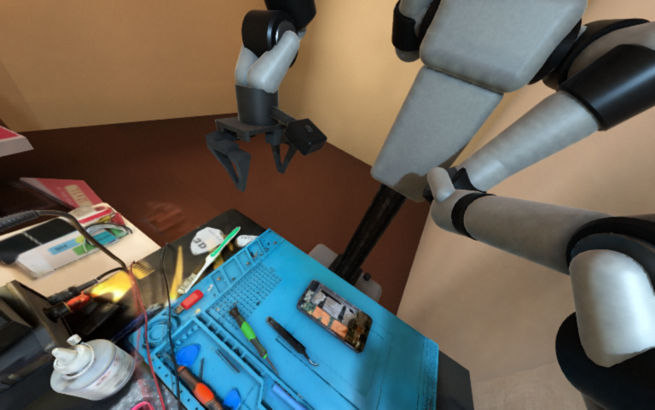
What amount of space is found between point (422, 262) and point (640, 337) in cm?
142.8

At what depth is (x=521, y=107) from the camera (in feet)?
4.714

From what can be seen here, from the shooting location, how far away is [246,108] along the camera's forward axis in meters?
0.262

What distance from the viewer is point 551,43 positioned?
0.297 meters

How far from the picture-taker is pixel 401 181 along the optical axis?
528 mm

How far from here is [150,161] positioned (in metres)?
1.638

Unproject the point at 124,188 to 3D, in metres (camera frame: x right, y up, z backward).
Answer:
(-1.404, 0.115, -1.375)

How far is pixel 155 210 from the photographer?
1.313m

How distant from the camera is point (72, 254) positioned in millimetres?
604

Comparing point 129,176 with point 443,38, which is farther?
point 129,176

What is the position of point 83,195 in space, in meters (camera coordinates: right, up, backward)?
(-1.469, 0.059, -1.193)

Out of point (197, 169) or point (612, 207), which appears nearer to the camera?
point (612, 207)

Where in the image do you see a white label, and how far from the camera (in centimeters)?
(209, 238), 44.9 centimeters

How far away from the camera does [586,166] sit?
550mm

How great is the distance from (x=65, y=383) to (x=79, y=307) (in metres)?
0.144

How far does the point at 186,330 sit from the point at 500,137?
59.9cm

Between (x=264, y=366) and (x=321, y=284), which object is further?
(x=321, y=284)

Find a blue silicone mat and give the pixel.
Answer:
[276,277]

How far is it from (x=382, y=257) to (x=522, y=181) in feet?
3.221
